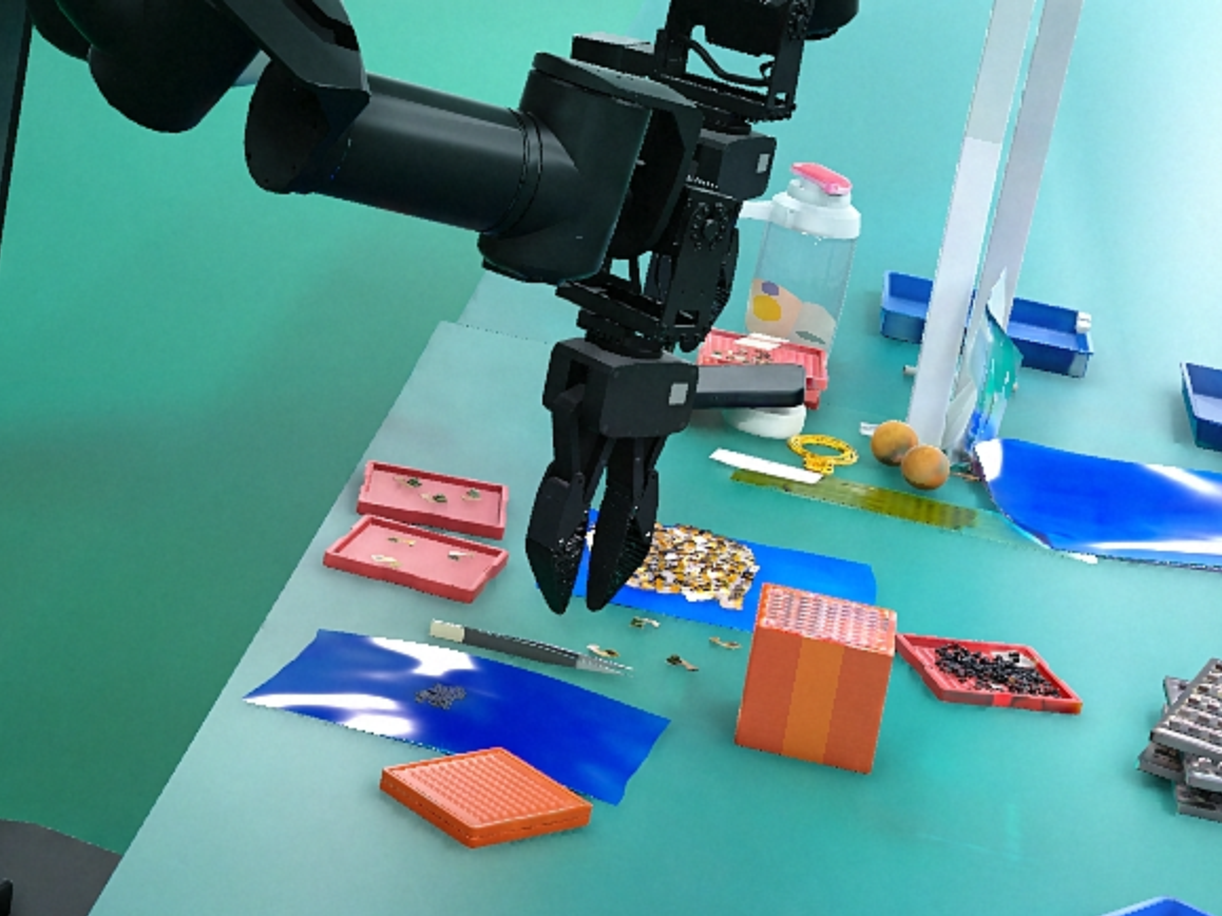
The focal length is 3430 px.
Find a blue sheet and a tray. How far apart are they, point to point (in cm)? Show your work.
Blue sheet: at (499, 703), depth ≈ 203.6 cm
Tray: at (391, 494), depth ≈ 238.1 cm
Gap across the image ≈ 14.9 cm
Depth gap = 238.1 − 203.6 = 34.5 cm
Total distance = √(gap across the image² + depth gap²) = √(14.9² + 34.5²) = 37.6 cm
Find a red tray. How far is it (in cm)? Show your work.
Location: (946, 682)
Edges: (912, 666), (1065, 682)
Size in pixels = √((1065 − 912)² + (682 − 666)²) = 154 px
Physical size ≈ 10.4 cm
Distance from the camera = focal length × physical size / size in pixels = 3430 × 10.4 / 154 = 231.6 cm
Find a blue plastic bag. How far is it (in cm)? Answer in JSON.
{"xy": [1064, 520], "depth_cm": 264.2}
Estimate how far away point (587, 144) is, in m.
1.998
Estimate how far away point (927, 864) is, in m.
1.942
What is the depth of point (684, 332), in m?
2.093
